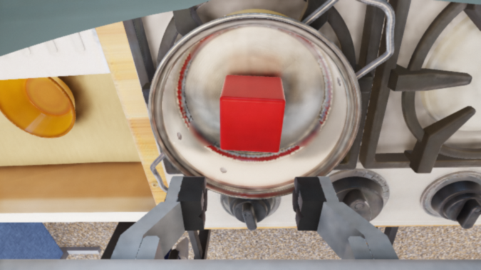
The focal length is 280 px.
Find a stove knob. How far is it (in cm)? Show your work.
Pixel: (463, 193)
Opposite edges: (449, 219), (470, 180)
Size in pixels = √((470 - 449)² + (219 - 180)²) = 44 px
Physical size ≈ 3.3 cm
Distance from the camera = focal length · physical size / size in pixels = 280 · 3.3 / 44 = 21.0 cm
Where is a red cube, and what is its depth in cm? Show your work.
Pixel: (250, 125)
Opposite edges: (250, 151), (253, 76)
Size in pixels = √((253 - 250)² + (151 - 76)²) = 75 px
Physical size ≈ 3.9 cm
Distance from the camera = focal length · physical size / size in pixels = 280 · 3.9 / 75 = 14.6 cm
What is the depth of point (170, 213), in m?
0.11
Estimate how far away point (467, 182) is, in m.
0.21
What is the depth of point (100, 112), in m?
0.32
